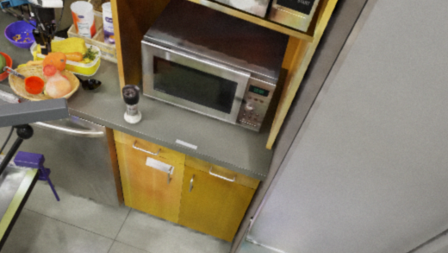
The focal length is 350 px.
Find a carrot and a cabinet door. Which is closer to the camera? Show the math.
Carrot: at (77, 56), depth ≈ 131.7 cm
Cabinet door: at (220, 198), depth ≈ 152.7 cm
Comparison: 131.7 < 152.7
Closer to the camera: carrot
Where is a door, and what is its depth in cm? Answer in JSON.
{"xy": [163, 199], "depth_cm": 169.1}
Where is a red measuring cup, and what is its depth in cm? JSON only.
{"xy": [36, 83], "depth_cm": 128.2}
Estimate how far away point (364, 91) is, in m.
0.641
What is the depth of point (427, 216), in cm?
87.6
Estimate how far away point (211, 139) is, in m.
1.311
